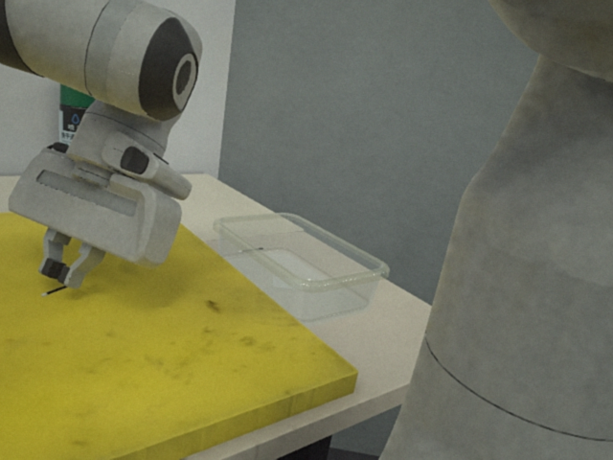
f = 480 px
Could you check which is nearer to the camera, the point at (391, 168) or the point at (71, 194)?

point at (71, 194)

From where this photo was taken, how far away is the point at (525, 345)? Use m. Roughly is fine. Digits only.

0.20

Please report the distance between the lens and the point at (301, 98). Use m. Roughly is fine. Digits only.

1.13

